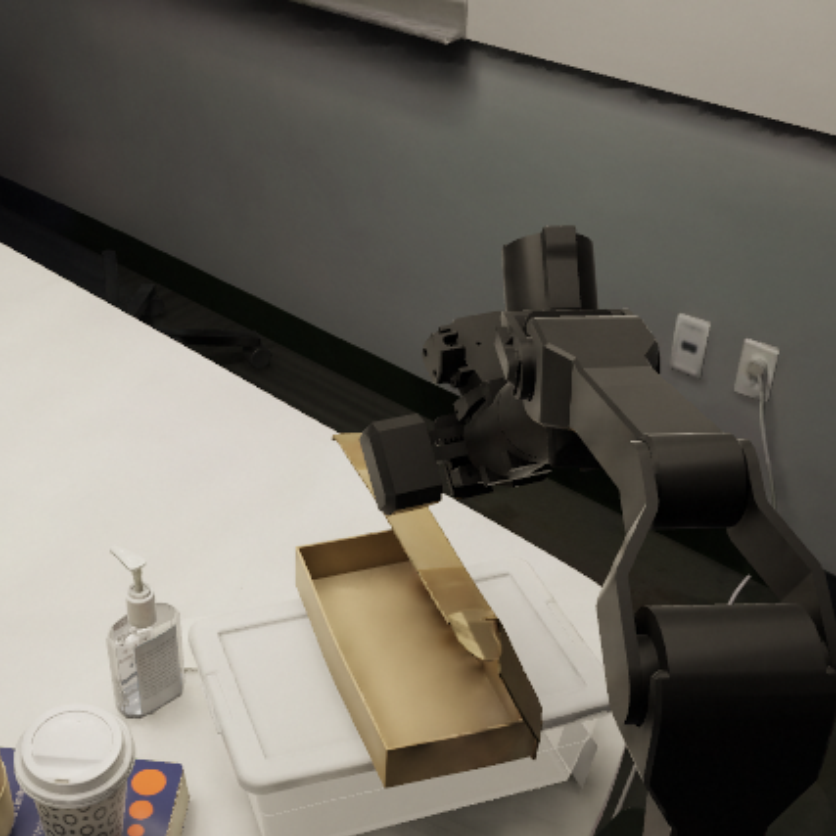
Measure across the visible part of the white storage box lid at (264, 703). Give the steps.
Real size ≈ 10.9 cm
Edges: (215, 724), (331, 677)
Size in pixels = √((331 − 215)² + (724 − 677)²) = 125 px
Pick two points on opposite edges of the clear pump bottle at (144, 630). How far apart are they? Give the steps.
Real size ≈ 6.9 cm
Edges: (107, 633), (181, 628)
Size in pixels = √((181 − 107)² + (633 − 628)²) = 74 px
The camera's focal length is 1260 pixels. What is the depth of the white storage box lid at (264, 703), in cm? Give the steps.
Depth = focal length × real size ÷ size in pixels = 1260 × 10.9 ÷ 125 = 109.9 cm
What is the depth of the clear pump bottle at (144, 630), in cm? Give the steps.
Depth = focal length × real size ÷ size in pixels = 1260 × 6.9 ÷ 74 = 117.5 cm
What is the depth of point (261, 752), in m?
1.003
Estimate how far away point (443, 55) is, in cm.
249.0
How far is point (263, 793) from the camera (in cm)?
98.2
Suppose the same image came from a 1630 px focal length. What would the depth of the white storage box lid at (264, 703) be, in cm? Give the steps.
Depth = focal length × real size ÷ size in pixels = 1630 × 10.9 ÷ 125 = 142.1 cm
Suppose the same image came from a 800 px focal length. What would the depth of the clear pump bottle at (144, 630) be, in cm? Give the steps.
Depth = focal length × real size ÷ size in pixels = 800 × 6.9 ÷ 74 = 74.6 cm
